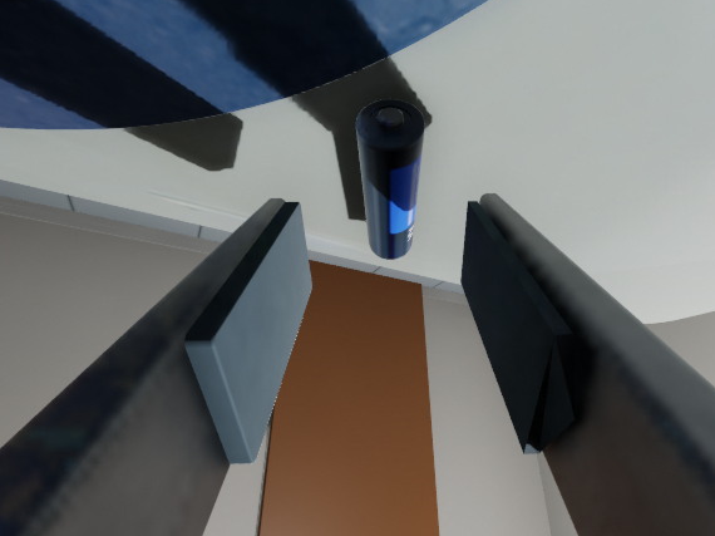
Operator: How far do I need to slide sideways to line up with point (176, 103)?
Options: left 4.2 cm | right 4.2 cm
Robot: left 4.2 cm
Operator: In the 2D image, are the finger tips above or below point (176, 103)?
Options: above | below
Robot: below
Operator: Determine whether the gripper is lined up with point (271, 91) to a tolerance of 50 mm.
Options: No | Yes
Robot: Yes
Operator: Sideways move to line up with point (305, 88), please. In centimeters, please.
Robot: Left 1.5 cm
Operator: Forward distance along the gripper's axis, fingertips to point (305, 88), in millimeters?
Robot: 6 mm
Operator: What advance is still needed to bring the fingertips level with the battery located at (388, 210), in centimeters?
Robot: 1.0 cm
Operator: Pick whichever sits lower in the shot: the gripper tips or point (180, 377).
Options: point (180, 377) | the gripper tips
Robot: point (180, 377)
